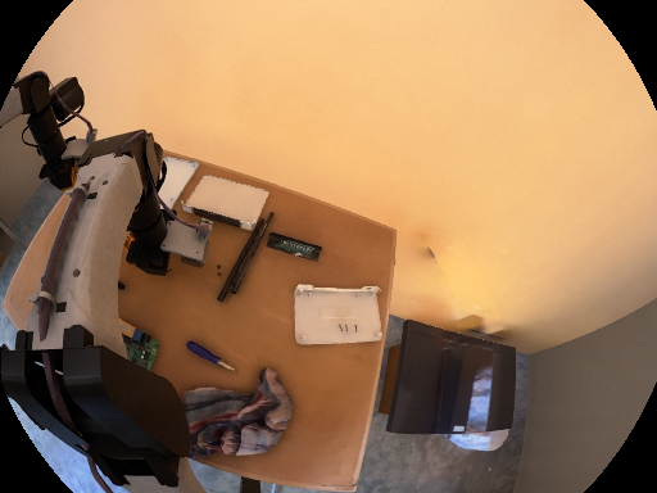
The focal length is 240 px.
Report the depth value at the white plastic cover located at (324,325). Give it in metres. Reply in plain English. Answer: Somewhere near 0.430 m.
What distance separates the blue handled screwdriver located at (205,352) from the camera, in metres? Reply in plain English. Answer: About 0.335 m.
How far is the spot at (339,321) from me, looking through this camera, in metres? Reply in plain English. Answer: I'd estimate 0.442 m.
What's the additional depth of the spot at (401,410) compared with the spot at (238,195), in metres? Reply in plain English. Answer: Just about 0.204 m.
From the camera's point of view, which is nearer: the long black antenna located at (241,254) or the patterned cloth located at (214,430)? Reply in plain English. Answer: The patterned cloth, I think.
Could you figure out which of the spot at (409,429) and the spot at (187,180) is farther away? Reply in plain English. Answer: The spot at (409,429) is deeper.
Pick the farther one: the spot at (439,410) or the spot at (109,290). Reply in plain English. Answer: The spot at (439,410).
distance from the patterned cloth located at (214,430) to the white plastic cover located at (324,325), in metres? Reply in plain English. Answer: Best guess: 0.267 m.
